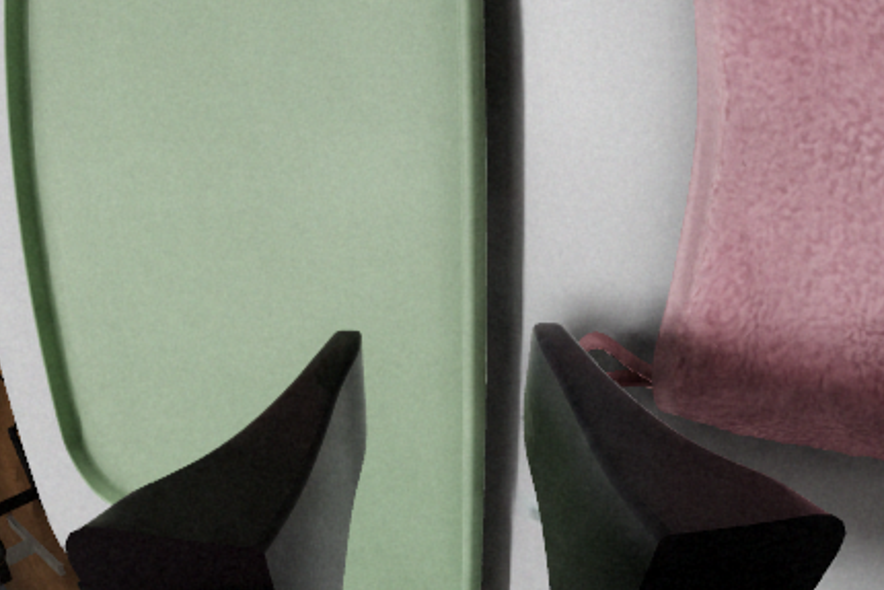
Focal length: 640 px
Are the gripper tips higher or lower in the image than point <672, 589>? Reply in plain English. The gripper tips are higher in the image.
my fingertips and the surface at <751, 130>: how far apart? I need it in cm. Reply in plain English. Right now, the surface at <751, 130> is 7.7 centimeters from the gripper tips.
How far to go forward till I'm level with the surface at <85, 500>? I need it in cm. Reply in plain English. Counting only the direction the gripper points, the surface at <85, 500> is ahead of the jaw tips by 14.8 centimeters.
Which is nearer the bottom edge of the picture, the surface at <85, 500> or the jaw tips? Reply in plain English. The surface at <85, 500> is nearer the bottom of the picture than the jaw tips.
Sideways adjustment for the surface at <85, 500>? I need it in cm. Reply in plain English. The lateral offset of the surface at <85, 500> from the gripper fingertips is 22.8 centimeters left.
